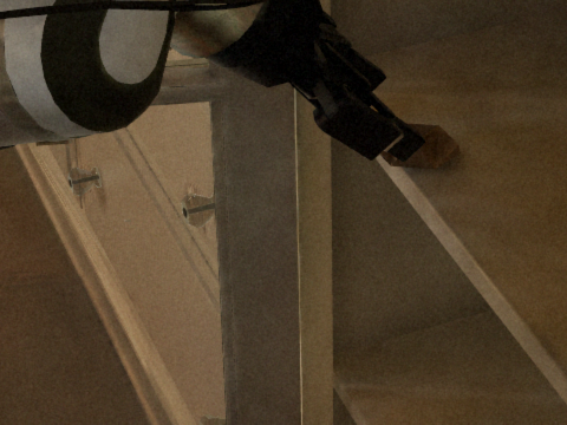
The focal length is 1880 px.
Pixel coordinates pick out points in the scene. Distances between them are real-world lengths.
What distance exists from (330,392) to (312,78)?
46.3 centimetres

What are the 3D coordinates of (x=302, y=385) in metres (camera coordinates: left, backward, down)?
(-0.016, -1.558, 0.143)

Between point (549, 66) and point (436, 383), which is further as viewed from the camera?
point (436, 383)

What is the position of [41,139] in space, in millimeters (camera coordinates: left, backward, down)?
(137, -1067, -41)

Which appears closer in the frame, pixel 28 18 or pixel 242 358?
pixel 28 18

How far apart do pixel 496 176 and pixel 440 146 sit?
44 millimetres

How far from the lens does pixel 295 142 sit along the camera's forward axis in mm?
1417

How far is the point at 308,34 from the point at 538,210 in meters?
0.21

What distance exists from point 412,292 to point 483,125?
0.888ft

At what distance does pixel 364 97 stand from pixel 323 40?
0.175 ft

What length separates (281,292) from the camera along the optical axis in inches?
57.48

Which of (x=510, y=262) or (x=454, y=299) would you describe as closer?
(x=510, y=262)

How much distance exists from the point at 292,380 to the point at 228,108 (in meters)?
0.27

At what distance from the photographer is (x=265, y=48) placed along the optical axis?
1.15 m

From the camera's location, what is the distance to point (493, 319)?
1.61 m

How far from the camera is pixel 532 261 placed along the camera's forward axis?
121.0 cm

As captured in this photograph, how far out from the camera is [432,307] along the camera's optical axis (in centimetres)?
159.2

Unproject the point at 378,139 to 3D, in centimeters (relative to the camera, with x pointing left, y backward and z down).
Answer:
(-6.0, -118.8, -4.6)

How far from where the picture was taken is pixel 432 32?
1431 millimetres

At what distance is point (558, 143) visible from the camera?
131.8 centimetres

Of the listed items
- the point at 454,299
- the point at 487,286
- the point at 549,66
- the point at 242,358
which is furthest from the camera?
the point at 454,299

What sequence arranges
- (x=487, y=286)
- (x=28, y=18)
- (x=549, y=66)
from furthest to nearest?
1. (x=549, y=66)
2. (x=487, y=286)
3. (x=28, y=18)

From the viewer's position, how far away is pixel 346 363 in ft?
5.15
